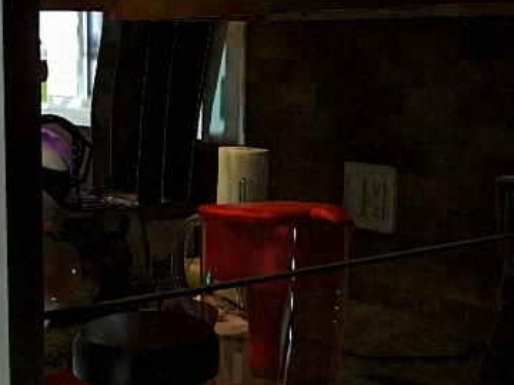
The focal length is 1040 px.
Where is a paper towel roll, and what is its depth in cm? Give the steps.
Position in the image: (244, 164)
Edge pixels: (218, 175), (268, 175)
Apparent size = 268 − 218 = 50 px
Real size ≈ 8.3 cm
Depth = focal length × real size ÷ apparent size = 1040 × 8.3 ÷ 50 = 172.6 cm
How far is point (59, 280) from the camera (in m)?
1.387
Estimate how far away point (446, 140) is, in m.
1.685
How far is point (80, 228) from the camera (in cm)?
148.7
